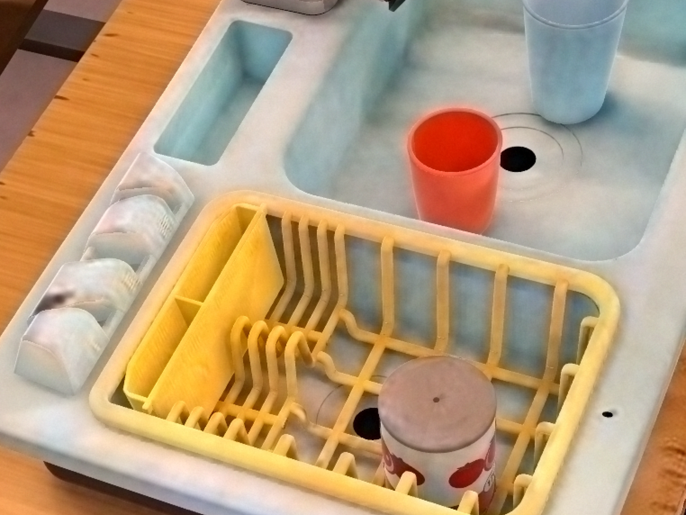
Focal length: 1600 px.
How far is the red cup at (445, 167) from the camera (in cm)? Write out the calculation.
Actual span ≈ 4.1 cm
Opposite edges: (409, 164), (498, 173)
Apparent span = √((498 − 409)² + (173 − 164)²) = 89 px
Depth = focal length × actual span ÷ apparent span = 1600 × 4.1 ÷ 89 = 73.7 cm
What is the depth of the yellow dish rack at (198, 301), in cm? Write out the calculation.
Actual span ≈ 18.7 cm
Opposite edges: (153, 287), (580, 422)
Apparent span = √((580 − 153)² + (422 − 287)²) = 448 px
Depth = focal length × actual span ÷ apparent span = 1600 × 18.7 ÷ 448 = 66.8 cm
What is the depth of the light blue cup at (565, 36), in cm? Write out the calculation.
Actual span ≈ 4.5 cm
Opposite edges: (525, 26), (616, 50)
Apparent span = √((616 − 525)² + (50 − 26)²) = 94 px
Depth = focal length × actual span ÷ apparent span = 1600 × 4.5 ÷ 94 = 76.6 cm
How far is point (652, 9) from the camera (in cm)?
80.6
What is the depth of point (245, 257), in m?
0.69
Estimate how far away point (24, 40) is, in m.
2.06
